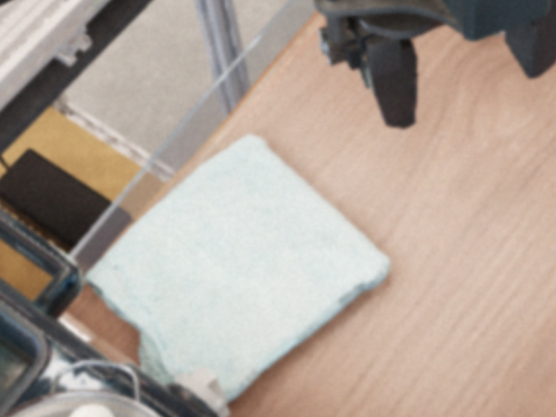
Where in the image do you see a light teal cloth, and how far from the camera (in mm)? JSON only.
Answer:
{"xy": [220, 296], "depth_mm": 574}

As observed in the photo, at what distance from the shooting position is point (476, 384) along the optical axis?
0.552 meters

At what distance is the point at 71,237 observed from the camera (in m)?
1.165

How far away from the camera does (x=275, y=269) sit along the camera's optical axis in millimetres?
578

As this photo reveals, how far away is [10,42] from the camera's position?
2.191 feet

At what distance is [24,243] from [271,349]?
0.400 ft

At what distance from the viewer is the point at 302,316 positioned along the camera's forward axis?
565 millimetres

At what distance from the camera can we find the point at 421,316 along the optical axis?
57.0 centimetres

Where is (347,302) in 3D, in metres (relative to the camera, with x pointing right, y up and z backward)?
(0.031, -0.043, -0.570)

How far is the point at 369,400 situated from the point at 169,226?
0.414ft

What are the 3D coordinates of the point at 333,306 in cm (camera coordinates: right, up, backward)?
(2.5, -4.4, -56.6)

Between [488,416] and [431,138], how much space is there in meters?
0.143

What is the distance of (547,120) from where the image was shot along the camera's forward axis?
61.4 cm

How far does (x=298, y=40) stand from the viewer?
653 millimetres

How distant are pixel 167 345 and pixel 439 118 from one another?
0.582 feet
